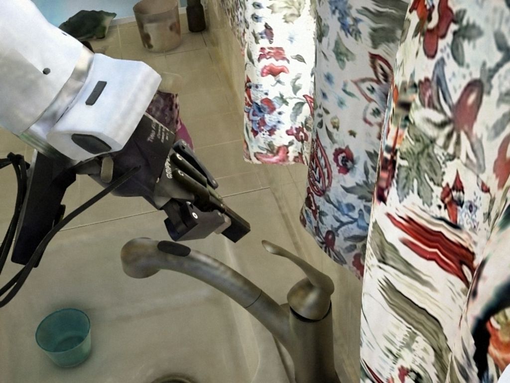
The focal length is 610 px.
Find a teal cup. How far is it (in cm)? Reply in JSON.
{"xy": [66, 346], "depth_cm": 111.5}
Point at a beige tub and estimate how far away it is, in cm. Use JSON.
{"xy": [164, 24], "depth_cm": 154.6}
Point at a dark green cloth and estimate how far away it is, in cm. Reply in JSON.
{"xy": [88, 28], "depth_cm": 169.4}
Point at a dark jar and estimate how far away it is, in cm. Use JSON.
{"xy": [193, 6], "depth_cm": 162.8}
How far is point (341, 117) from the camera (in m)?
0.452
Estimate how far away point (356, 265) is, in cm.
51.3
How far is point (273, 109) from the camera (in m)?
0.603
